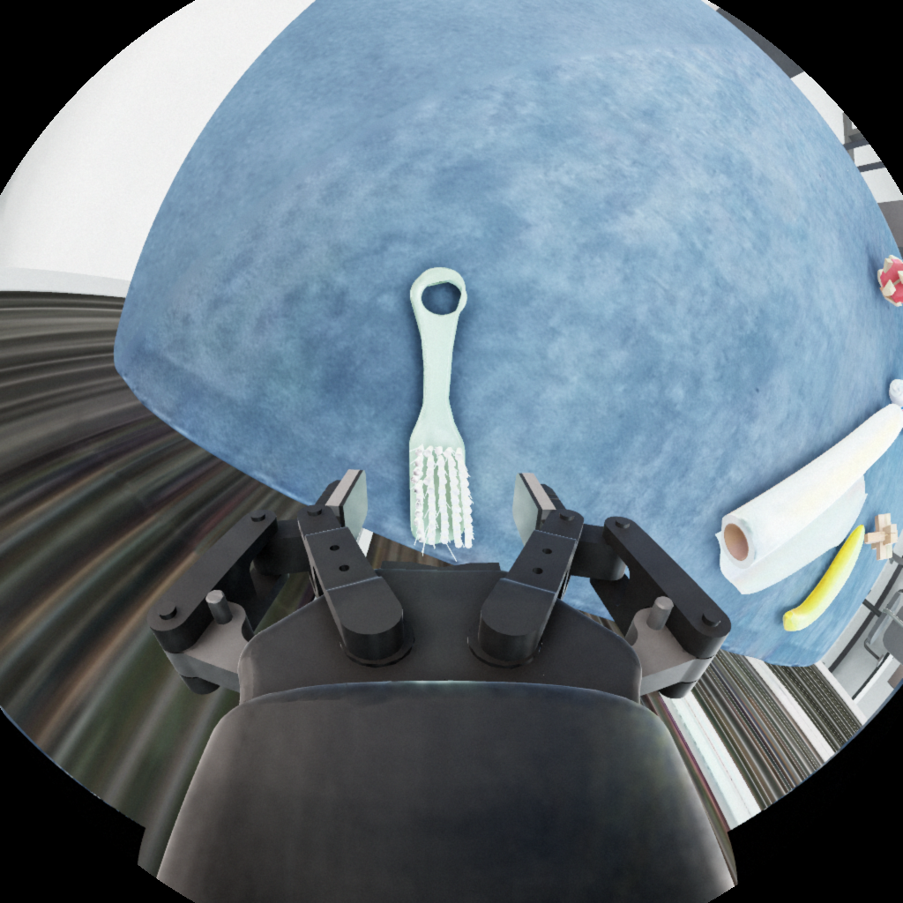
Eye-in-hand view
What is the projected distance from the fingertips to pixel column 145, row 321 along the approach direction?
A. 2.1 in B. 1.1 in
A
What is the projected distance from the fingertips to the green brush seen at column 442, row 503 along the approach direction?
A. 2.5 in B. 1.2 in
B
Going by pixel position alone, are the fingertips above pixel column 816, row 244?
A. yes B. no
B
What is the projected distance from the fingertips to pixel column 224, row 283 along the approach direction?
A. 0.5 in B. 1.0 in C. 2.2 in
C
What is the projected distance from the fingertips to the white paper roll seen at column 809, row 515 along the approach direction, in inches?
0.5 in
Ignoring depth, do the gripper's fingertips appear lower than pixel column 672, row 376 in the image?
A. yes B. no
A
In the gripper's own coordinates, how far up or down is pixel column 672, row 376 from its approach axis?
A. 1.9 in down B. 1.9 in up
B
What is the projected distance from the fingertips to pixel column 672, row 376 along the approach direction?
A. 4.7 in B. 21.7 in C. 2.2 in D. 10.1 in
C
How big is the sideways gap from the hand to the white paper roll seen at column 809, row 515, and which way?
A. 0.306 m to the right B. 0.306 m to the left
A
